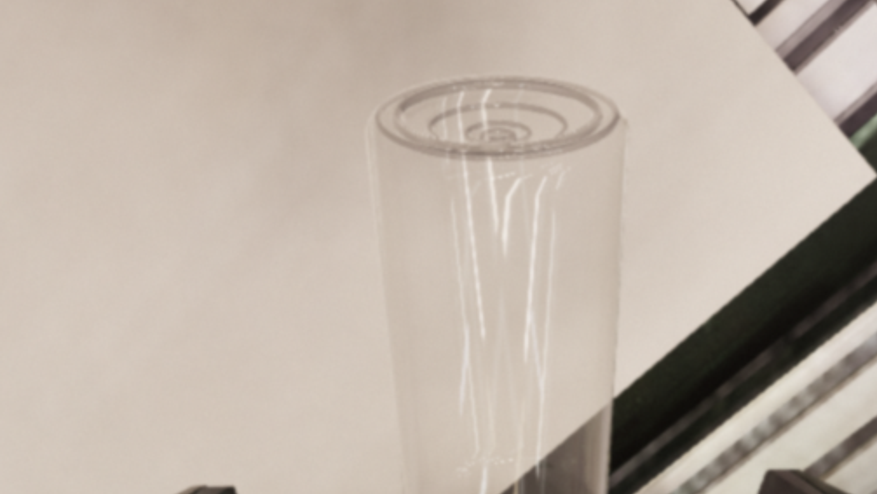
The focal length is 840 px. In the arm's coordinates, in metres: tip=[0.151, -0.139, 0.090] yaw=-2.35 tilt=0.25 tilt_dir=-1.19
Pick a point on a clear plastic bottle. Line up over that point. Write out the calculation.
Clear plastic bottle: at (469, 405)
Where the gripper would land: (477, 304)
Offset right in the image ≈ -0.002 m
Offset up in the image ≈ -0.028 m
Image right, in the arm's axes = (cos(yaw), sin(yaw)) = (cos(-2.35), sin(-2.35)) = (-0.703, -0.711)
Image up, in the arm's axes = (-sin(yaw), cos(yaw)) = (0.711, -0.703)
Move = offset right · image right + offset up · image up = -0.002 · (-0.703, -0.711) + (-0.028) · (0.711, -0.703) = (-0.019, 0.021) m
New position = tip + move = (0.151, -0.139) + (-0.019, 0.021) = (0.132, -0.118) m
Distance to move = √((-0.019)² + 0.021²) = 0.028 m
Already lined up (within 0.02 m)? 0.028 ≥ 0.02, so no
